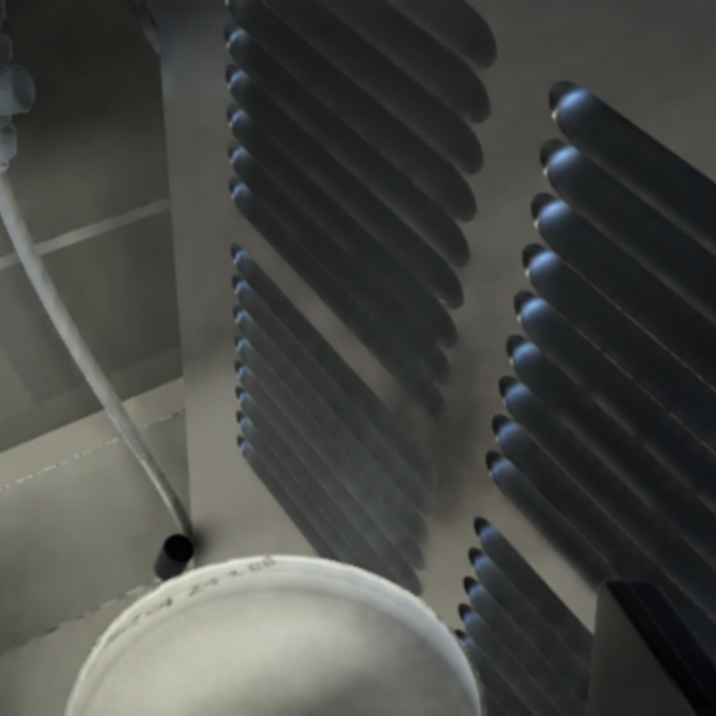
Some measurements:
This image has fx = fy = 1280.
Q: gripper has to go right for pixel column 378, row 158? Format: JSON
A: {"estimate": true}
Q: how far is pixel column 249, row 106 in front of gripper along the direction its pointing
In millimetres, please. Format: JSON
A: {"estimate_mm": 162}
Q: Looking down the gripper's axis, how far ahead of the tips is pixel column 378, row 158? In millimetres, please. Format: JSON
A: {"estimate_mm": 118}
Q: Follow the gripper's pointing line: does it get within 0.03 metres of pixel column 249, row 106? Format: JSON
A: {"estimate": false}
